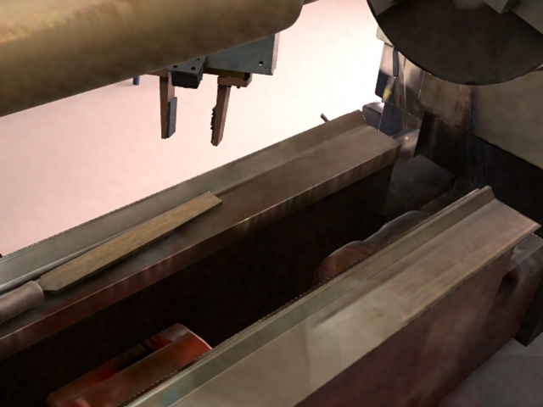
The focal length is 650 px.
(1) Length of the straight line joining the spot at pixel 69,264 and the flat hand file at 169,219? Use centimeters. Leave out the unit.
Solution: 11
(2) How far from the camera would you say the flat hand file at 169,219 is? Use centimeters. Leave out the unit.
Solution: 62
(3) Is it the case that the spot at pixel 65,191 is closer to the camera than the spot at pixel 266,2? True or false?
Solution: false
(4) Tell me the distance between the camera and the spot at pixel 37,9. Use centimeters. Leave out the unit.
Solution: 31
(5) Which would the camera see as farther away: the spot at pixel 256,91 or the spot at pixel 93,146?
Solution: spot at pixel 256,91
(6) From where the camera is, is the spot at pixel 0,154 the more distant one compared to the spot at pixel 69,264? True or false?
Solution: true
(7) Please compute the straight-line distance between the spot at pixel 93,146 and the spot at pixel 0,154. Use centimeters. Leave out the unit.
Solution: 30
